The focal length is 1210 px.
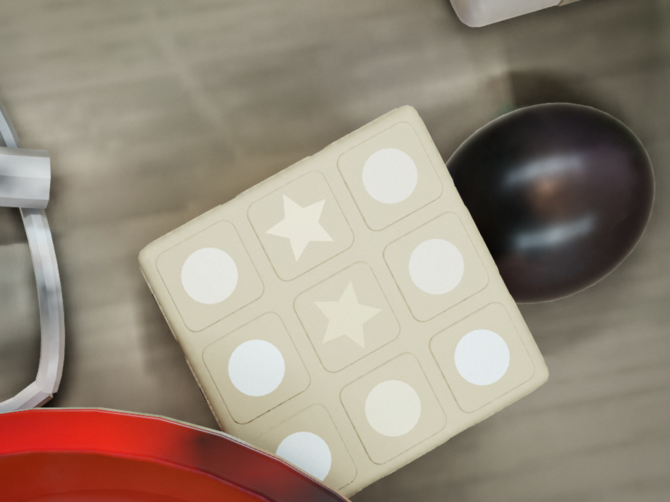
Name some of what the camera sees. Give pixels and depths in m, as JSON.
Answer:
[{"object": "cream square block", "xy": [329, 300], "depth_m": 0.211}]

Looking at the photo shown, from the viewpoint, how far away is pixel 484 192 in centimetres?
24.4

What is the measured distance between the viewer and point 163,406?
0.264 meters

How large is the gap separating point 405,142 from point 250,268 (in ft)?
0.116

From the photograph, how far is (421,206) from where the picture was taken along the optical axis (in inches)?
8.39

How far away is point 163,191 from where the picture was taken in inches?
10.51

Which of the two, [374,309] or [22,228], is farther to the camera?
[22,228]

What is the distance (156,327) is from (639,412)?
109 mm

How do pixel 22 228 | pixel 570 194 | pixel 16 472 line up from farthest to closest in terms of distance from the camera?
pixel 22 228
pixel 570 194
pixel 16 472

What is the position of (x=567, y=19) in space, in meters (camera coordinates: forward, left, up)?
(0.275, -0.053, 0.053)

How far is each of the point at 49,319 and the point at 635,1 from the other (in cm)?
14.8

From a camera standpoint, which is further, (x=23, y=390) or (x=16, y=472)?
(x=23, y=390)

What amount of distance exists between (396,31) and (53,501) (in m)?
0.126

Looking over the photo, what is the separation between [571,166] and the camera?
242 millimetres

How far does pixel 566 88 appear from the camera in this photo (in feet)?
0.900

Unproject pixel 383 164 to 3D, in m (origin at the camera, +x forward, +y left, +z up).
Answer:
(0.213, -0.009, 0.015)

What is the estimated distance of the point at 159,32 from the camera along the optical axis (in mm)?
269

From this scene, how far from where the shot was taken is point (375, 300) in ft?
0.695
